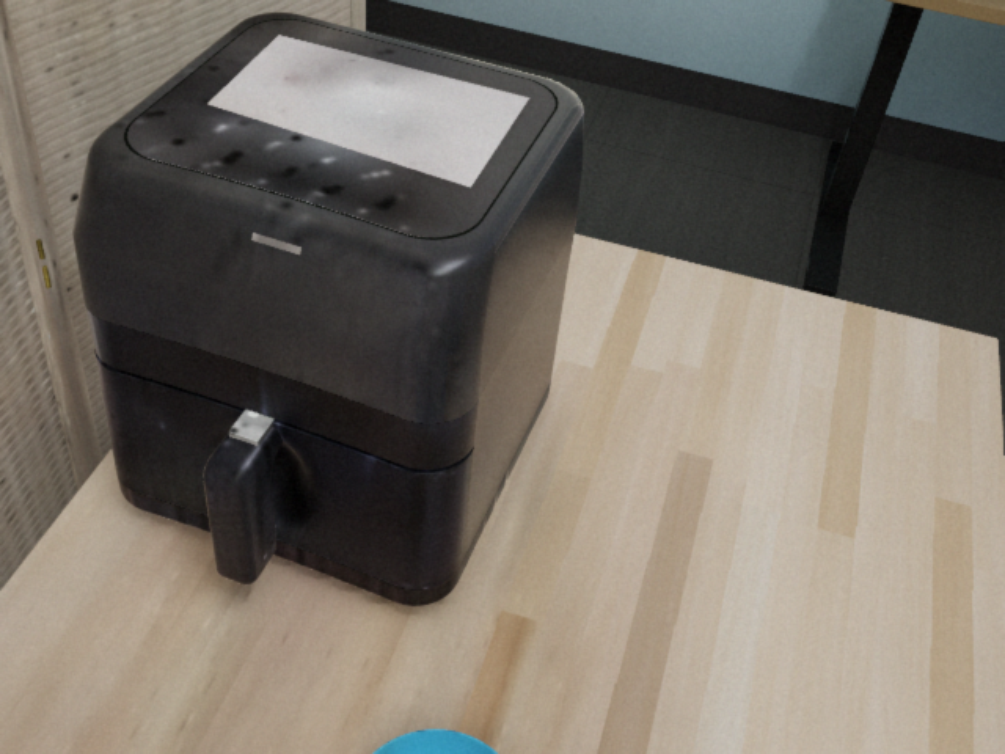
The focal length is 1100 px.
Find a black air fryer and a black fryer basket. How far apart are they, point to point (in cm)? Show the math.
Black air fryer: at (371, 340), depth ~ 67.8 cm
Black fryer basket: at (383, 525), depth ~ 78.6 cm
Difference across the image ~ 12.9 cm
Depth difference = 78.6 - 67.8 = 10.8 cm
Distance = sqrt(difference across the image**2 + depth difference**2) = sqrt(12.9**2 + 10.8**2) = 16.8 cm
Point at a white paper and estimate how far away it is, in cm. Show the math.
Pixel: (379, 104)
Opposite edges: (235, 75), (500, 142)
Size in the image = sqrt((500 - 235)**2 + (142 - 75)**2) = 273 px
True size ~ 20.0 cm
Depth = focal length * true size / size in the image = 1100 * 20.0 / 273 = 80.6 cm
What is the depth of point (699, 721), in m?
0.80
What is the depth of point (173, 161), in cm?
70.4
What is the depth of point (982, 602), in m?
0.91
